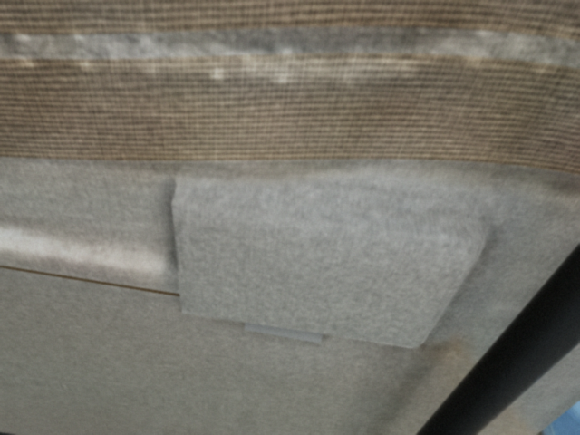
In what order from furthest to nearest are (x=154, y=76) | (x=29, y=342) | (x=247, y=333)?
(x=29, y=342) → (x=247, y=333) → (x=154, y=76)

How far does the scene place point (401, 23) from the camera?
0.09m

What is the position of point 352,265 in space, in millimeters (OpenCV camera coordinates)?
(36, 27, 127)

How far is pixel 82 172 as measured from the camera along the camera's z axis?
12.7 cm

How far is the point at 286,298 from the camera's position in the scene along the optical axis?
0.14 meters

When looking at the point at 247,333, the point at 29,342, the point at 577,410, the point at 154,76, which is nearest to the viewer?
the point at 154,76

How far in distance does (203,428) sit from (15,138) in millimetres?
334

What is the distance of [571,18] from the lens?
0.09 m

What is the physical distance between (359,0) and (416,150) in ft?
0.23

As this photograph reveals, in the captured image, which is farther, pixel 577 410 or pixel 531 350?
pixel 577 410

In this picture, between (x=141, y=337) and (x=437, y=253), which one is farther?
(x=141, y=337)

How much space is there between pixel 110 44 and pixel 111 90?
1.9 cm

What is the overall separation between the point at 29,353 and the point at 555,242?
43.9 cm

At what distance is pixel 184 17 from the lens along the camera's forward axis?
94mm

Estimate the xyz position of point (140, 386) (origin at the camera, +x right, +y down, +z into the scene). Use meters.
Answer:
(-0.158, 0.178, 0.232)

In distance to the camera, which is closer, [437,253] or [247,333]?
[437,253]

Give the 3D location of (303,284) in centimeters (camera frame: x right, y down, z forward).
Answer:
(0.8, 4.1, 13.5)

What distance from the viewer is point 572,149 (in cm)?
11.2

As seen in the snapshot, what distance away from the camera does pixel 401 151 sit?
0.375ft

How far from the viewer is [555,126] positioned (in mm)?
107

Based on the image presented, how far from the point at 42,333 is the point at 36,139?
186mm

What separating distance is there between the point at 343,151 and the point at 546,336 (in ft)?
0.45

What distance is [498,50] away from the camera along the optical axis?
0.10 m
